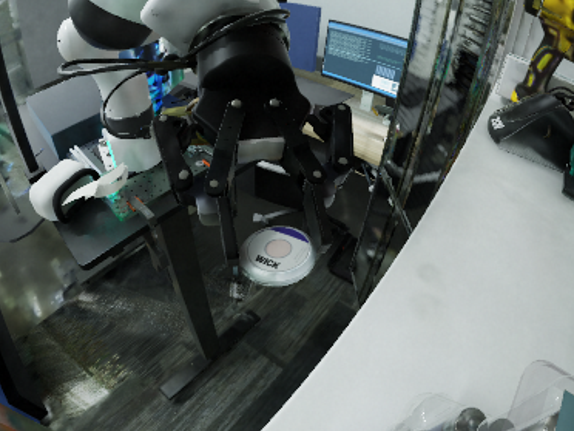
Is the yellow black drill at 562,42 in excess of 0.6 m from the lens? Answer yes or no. no
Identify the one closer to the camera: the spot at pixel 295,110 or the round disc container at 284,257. round disc container at 284,257
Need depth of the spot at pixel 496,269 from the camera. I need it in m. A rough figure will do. 0.20
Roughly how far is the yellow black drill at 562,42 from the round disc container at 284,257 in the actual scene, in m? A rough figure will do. 0.49
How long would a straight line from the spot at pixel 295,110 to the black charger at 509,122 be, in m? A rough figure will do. 0.30
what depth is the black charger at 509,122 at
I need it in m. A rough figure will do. 0.34
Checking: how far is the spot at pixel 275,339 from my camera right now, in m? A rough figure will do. 1.58
